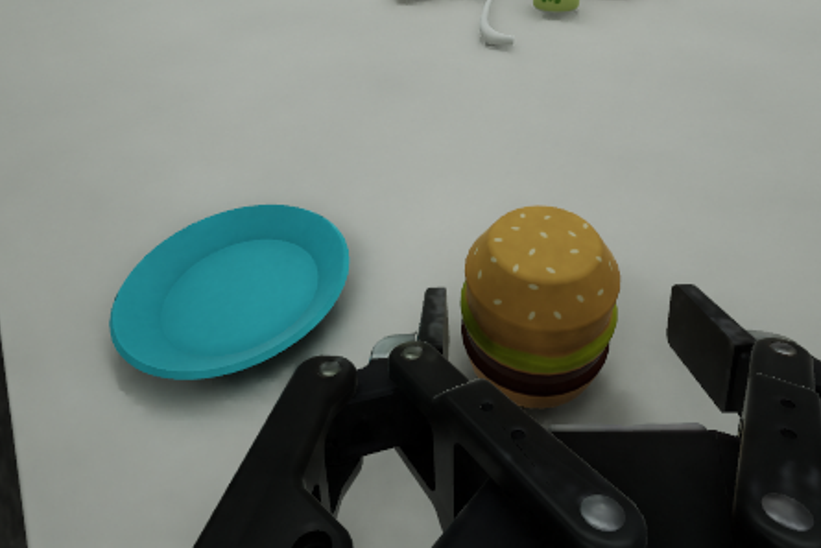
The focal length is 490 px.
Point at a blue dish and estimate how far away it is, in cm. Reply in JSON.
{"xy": [174, 325], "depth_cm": 20.1}
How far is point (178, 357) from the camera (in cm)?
18.5
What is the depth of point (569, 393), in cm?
16.3
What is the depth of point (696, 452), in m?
0.087
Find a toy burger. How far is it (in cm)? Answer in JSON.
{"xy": [526, 320], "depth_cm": 14.1}
